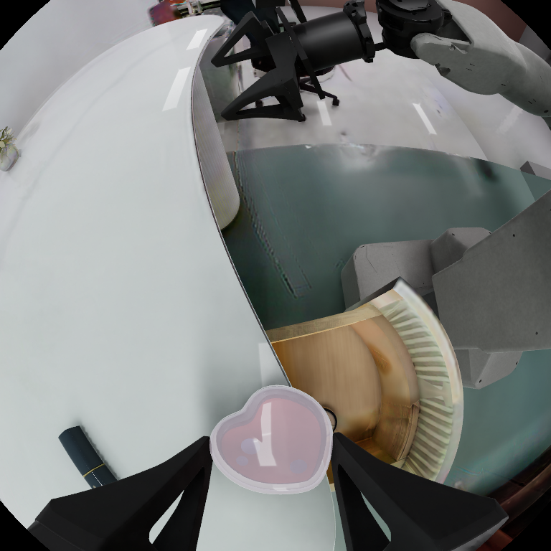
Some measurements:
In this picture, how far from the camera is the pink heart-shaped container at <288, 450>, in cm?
About 8.3 cm
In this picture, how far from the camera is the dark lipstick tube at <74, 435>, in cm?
About 11.2 cm
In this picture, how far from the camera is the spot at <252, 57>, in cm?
About 21.2 cm
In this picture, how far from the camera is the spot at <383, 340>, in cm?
About 29.0 cm
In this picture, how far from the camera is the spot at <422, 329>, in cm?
About 21.5 cm
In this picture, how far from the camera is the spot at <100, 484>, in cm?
About 9.7 cm
